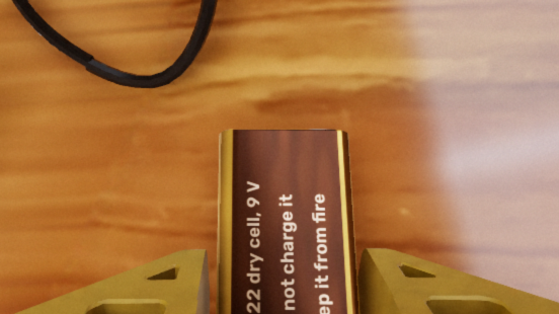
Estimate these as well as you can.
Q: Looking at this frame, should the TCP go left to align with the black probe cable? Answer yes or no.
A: Yes.
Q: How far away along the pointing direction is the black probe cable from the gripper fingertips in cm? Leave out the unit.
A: 5.3
